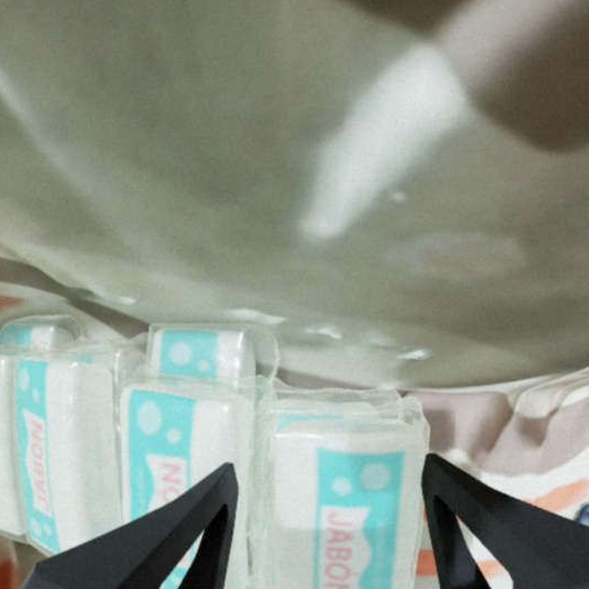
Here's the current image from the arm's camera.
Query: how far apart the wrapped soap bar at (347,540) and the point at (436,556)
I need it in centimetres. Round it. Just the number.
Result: 3
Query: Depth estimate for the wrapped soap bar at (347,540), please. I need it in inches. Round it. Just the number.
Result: 4
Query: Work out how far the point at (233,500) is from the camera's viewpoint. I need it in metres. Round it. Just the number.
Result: 0.10
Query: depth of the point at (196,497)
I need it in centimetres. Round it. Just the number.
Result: 7
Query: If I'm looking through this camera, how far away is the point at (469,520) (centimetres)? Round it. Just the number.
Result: 6
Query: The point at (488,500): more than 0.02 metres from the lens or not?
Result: yes
